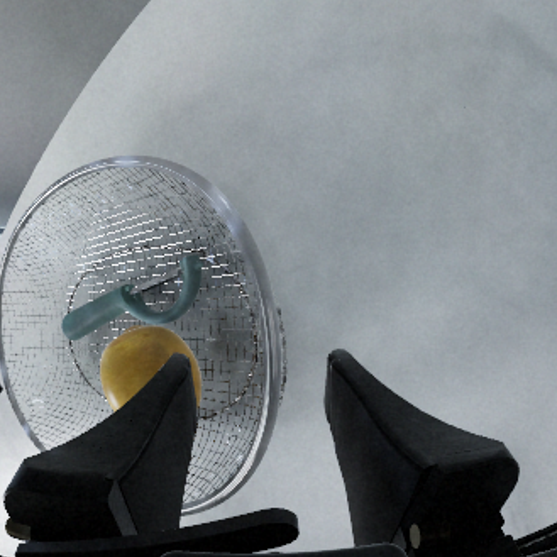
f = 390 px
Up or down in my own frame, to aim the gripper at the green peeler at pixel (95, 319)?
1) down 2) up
1) down
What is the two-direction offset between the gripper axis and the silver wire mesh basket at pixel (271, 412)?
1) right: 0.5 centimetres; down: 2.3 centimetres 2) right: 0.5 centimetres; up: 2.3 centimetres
1) right: 0.5 centimetres; down: 2.3 centimetres
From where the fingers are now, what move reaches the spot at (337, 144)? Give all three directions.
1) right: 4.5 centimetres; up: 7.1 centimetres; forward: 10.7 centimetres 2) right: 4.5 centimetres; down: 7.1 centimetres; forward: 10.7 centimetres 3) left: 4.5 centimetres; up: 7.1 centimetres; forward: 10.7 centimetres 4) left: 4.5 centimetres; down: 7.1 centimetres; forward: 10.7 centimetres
1) right: 4.5 centimetres; up: 7.1 centimetres; forward: 10.7 centimetres
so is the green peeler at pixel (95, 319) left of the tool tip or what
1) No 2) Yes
2) Yes
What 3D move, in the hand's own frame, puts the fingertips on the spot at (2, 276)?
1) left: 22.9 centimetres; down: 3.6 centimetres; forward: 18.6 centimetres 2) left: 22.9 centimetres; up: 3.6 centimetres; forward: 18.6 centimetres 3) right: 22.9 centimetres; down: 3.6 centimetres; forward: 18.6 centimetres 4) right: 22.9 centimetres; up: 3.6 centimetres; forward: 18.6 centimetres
1) left: 22.9 centimetres; down: 3.6 centimetres; forward: 18.6 centimetres
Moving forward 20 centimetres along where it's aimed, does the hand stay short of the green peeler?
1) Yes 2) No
2) No
